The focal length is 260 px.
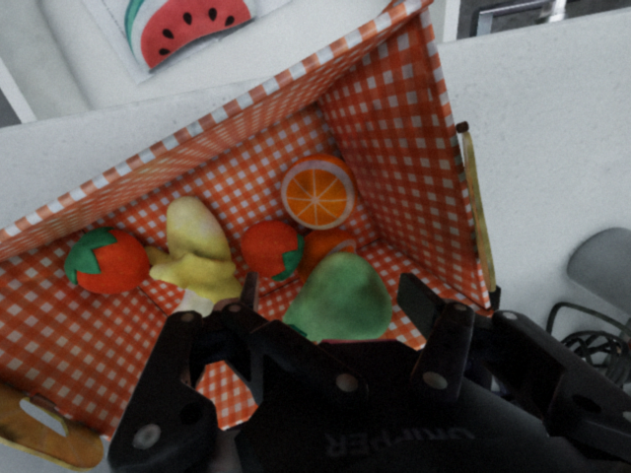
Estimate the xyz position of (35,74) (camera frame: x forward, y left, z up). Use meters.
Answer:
(0.214, 0.251, 0.145)

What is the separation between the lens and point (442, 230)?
0.557 feet

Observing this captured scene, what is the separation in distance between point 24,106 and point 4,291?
6.56 inches

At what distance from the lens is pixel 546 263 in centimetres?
32.5

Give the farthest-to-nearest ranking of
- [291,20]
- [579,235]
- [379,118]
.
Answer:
[579,235] > [291,20] > [379,118]

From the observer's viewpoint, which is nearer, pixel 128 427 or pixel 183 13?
pixel 128 427

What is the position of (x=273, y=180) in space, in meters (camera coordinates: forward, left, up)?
(0.206, 0.035, 0.044)

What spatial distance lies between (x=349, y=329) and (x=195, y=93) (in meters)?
0.184

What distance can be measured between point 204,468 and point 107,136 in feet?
0.662

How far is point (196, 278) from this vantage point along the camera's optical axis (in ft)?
0.559

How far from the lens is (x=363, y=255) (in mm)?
248

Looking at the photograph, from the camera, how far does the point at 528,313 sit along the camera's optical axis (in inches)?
14.33

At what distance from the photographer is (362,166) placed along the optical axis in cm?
19.6

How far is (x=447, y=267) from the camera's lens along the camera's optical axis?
19.0cm

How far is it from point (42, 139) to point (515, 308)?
49.4 centimetres

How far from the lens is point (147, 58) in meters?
0.256

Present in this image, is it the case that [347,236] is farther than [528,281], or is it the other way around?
[528,281]
